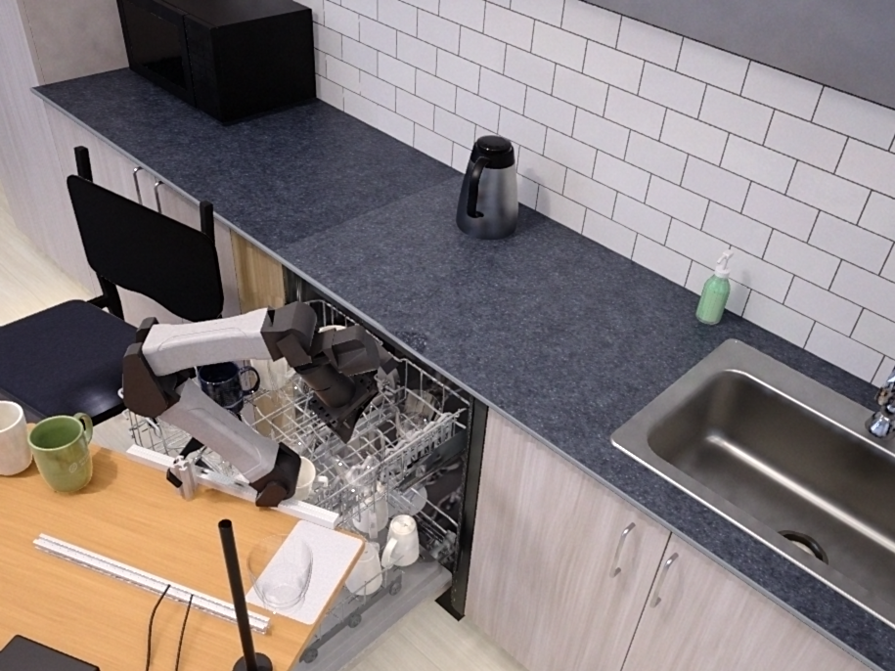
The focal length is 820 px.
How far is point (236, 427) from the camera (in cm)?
132.2
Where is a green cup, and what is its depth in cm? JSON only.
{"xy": [51, 447], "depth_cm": 138.9}
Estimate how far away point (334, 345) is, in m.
1.20
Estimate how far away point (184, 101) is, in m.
2.34
